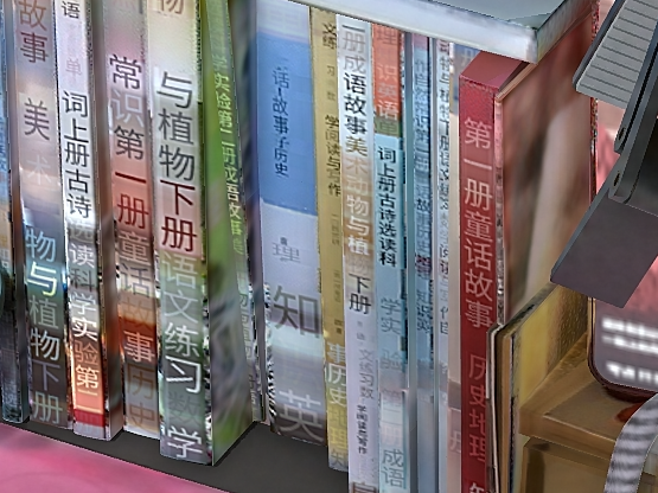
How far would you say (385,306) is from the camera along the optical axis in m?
2.07

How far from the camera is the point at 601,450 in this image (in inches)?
79.07

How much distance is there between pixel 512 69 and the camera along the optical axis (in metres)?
1.95

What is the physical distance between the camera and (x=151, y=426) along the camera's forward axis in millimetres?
2158

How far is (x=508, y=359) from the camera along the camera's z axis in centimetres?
199.7

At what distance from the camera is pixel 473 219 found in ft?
6.50

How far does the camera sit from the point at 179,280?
210.2 cm

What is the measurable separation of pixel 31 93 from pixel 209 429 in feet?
0.49

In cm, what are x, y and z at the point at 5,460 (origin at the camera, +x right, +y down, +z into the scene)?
(-12.1, 8.0, 213.0)

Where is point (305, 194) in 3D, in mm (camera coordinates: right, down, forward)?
(-9, -19, 2093)

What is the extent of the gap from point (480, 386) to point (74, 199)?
0.589 ft

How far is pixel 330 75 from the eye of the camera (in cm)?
204.1

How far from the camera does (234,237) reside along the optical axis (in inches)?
82.98

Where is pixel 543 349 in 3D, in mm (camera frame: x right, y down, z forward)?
(76, 36, 2023)

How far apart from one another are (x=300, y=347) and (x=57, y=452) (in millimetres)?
99

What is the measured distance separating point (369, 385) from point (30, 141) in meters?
0.15
